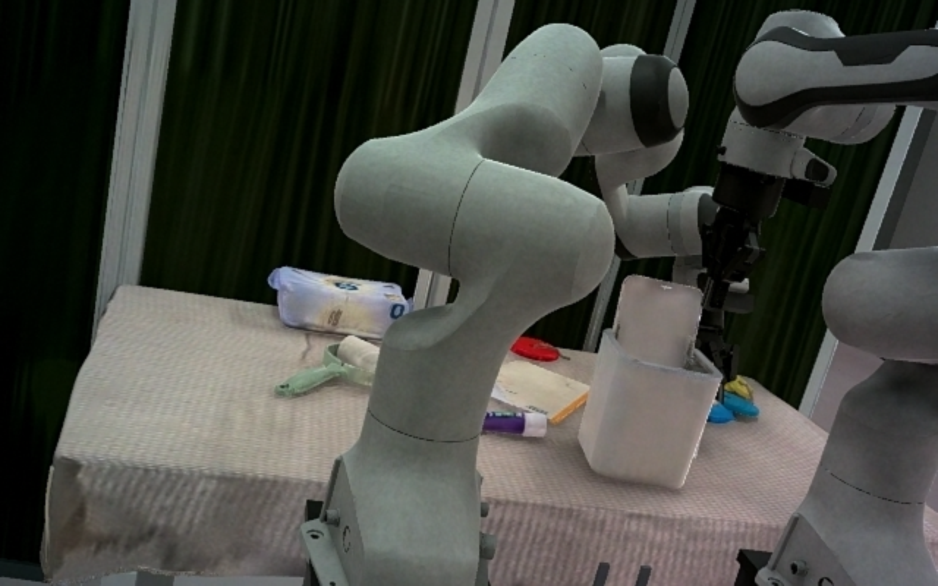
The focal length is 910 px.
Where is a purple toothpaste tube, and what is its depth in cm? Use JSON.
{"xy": [500, 422], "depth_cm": 123.7}
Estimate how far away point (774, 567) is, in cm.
100.8
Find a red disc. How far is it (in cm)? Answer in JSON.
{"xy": [521, 345], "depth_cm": 163.7}
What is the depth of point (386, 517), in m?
0.784
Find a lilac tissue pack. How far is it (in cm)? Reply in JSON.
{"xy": [343, 305], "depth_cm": 147.3}
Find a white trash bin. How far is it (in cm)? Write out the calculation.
Pixel: (648, 435)
Edges: (631, 481), (679, 284)
Size in pixels = sqrt((679 - 631)**2 + (481 - 284)**2) = 203 px
True size ~ 27.8 cm
Distance from the camera = focal length * true size / size in pixels = 910 * 27.8 / 203 = 124.6 cm
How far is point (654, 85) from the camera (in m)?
0.984
